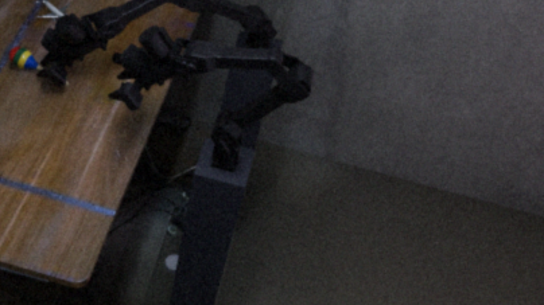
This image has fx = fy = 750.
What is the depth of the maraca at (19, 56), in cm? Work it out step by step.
Physical size ~ 7.4 cm
Edge pixels: (12, 49), (31, 68)
Size in pixels = sqrt((31 - 12)**2 + (68 - 49)**2) = 27 px
Depth = focal length * physical size / size in pixels = 750 * 7.4 / 27 = 205.6 cm
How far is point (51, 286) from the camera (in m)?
2.685
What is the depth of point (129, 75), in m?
1.910
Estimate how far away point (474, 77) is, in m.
2.812
